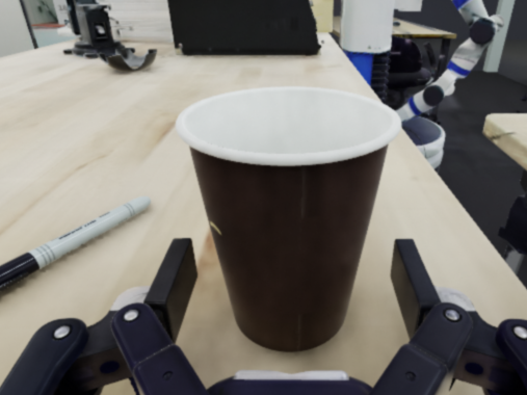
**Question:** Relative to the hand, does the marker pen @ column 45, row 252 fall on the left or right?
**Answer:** Left, that's it.

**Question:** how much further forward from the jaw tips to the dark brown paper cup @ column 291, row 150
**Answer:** Around 4.5 centimeters forward.

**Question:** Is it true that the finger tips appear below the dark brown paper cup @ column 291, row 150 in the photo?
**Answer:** Yes.

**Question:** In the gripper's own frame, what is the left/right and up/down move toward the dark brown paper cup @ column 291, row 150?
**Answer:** Move 0.2 centimeters left and 2.4 centimeters up.

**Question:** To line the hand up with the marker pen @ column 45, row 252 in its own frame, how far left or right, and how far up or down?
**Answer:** Go 15.1 centimeters left and 4.0 centimeters down.

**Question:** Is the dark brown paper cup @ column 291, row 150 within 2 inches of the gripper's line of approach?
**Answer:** yes

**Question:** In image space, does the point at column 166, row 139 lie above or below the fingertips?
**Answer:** In the 2D image, the point at column 166, row 139 is above the fingertips.

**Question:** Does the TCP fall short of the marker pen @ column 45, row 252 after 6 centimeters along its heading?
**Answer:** no

